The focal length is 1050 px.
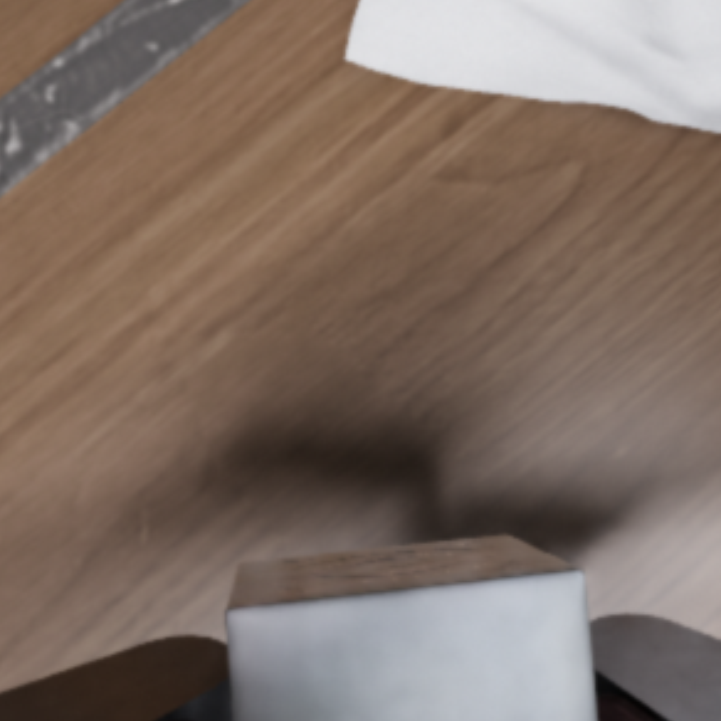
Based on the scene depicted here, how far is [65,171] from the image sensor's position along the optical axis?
291 millimetres

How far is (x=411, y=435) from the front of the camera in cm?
28.0

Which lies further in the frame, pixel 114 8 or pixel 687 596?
pixel 114 8

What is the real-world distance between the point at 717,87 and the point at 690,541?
4.71 inches

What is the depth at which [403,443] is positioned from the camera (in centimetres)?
28.0

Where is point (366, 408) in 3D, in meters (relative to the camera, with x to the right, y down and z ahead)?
(0.002, 0.013, 0.281)

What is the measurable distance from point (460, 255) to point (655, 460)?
2.96 inches

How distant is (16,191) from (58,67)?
0.116 ft

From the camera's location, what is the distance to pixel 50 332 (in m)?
0.289

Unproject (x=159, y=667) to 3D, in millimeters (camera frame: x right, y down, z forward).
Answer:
(-32, 50, 174)

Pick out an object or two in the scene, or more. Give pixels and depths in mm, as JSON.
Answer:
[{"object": "block", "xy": [458, 653], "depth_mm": 153}]

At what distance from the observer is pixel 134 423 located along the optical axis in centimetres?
28.6

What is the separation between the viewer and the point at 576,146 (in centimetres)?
28.0

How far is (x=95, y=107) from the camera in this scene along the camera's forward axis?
0.291m

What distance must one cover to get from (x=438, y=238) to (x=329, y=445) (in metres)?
0.062

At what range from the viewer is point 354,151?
0.285 meters
